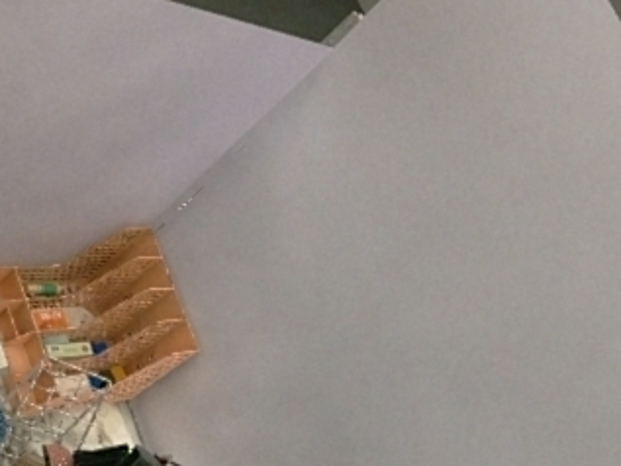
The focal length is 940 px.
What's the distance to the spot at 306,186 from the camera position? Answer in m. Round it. Around 1.9 m.
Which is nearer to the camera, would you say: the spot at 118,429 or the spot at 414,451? The spot at 414,451.
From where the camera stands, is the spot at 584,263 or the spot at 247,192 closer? The spot at 584,263.
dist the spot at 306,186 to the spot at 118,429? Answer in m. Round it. Around 0.8 m.
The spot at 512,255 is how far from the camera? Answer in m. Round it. Around 1.6 m.
